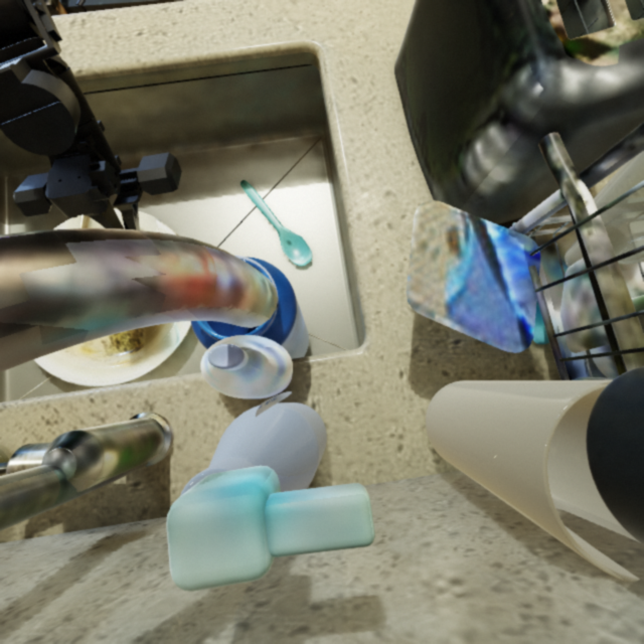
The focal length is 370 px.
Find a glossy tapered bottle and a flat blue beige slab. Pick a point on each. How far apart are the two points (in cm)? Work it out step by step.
Glossy tapered bottle: at (238, 363), depth ~ 20.9 cm
Flat blue beige slab: at (448, 260), depth ~ 33.1 cm
Gap in the image plane ~ 17.7 cm
Depth gap = 33.1 - 20.9 = 12.2 cm
Distance = sqrt(gap in the image plane**2 + depth gap**2) = sqrt(17.7**2 + 12.2**2) = 21.5 cm
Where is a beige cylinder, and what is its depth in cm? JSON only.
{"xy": [498, 430], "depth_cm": 22.7}
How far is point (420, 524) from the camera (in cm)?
26.4
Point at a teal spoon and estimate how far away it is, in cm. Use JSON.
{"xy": [294, 244], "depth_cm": 59.2}
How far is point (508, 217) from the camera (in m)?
0.42
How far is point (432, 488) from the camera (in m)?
0.34
